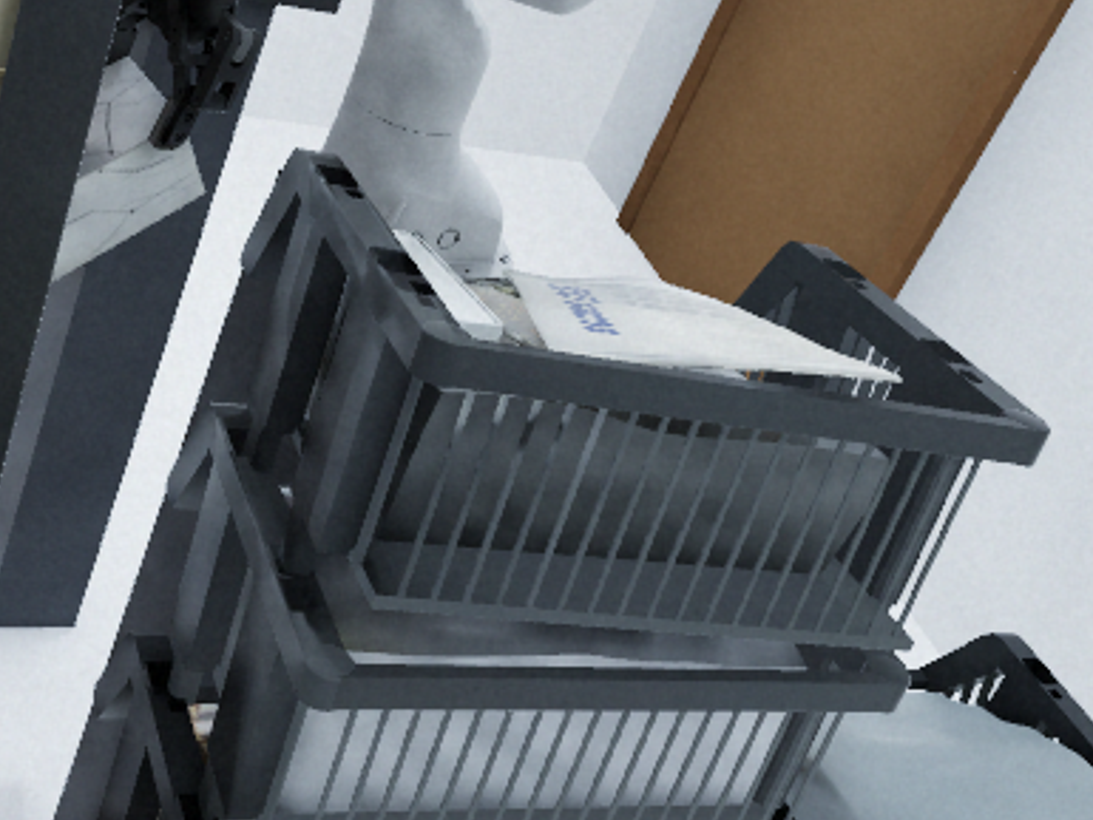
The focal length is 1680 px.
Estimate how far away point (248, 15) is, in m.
2.018
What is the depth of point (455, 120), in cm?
147.6
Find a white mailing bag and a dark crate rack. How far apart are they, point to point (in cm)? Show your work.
White mailing bag: at (651, 313), depth ≈ 109.3 cm
Dark crate rack: at (322, 231), depth ≈ 101.0 cm
Difference in the image plane ≈ 21.8 cm
Depth difference = 109.3 - 101.0 = 8.3 cm
Distance = sqrt(difference in the image plane^2 + depth difference^2) = sqrt(21.8^2 + 8.3^2) = 23.3 cm
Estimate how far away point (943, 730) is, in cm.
145.9
